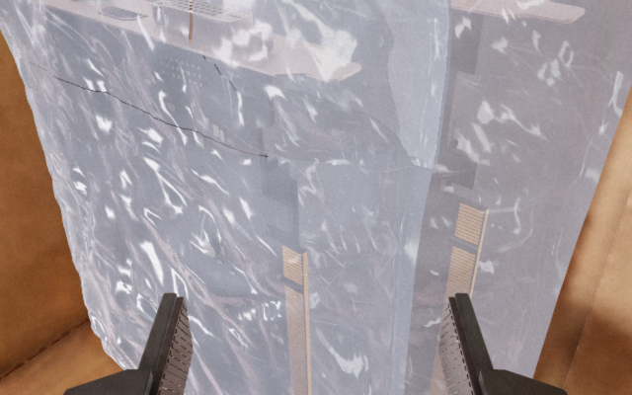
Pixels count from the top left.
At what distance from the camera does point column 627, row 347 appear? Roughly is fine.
0.15 metres
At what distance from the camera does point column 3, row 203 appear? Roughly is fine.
0.21 metres
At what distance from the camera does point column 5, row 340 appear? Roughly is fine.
0.24 metres
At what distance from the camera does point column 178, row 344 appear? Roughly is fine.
0.13 metres
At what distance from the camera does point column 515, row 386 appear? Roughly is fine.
0.11 metres
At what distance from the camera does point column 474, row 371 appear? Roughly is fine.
0.12 metres
